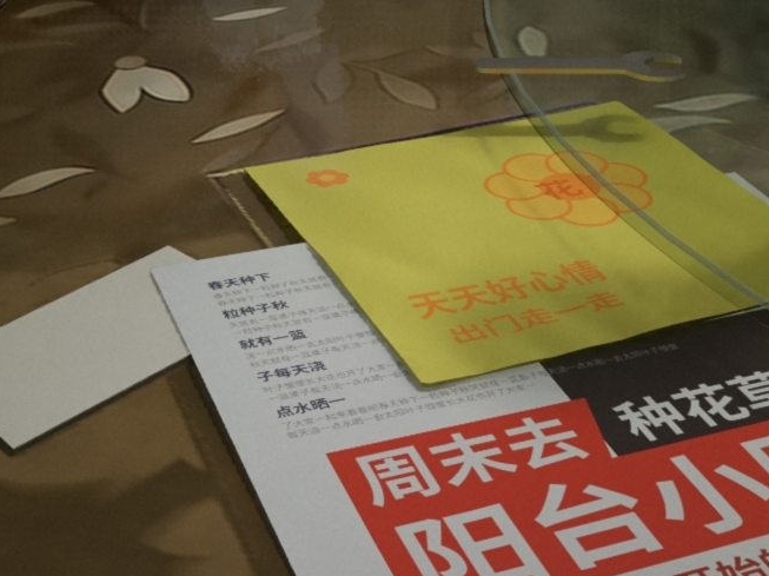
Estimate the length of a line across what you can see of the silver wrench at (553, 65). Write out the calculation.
True size: about 6.5 cm
Opposite edges: (473, 65), (648, 65)
Apparent size = 648 - 473 = 175 px
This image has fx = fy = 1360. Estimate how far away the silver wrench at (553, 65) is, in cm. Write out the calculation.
Depth = focal length * true size / apparent size = 1360 * 6.5 / 175 = 50.5 cm
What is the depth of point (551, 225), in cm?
45.2
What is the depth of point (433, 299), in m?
0.410
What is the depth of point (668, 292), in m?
0.417
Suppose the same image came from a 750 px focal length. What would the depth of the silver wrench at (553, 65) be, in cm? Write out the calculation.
Depth = focal length * true size / apparent size = 750 * 6.5 / 175 = 27.9 cm
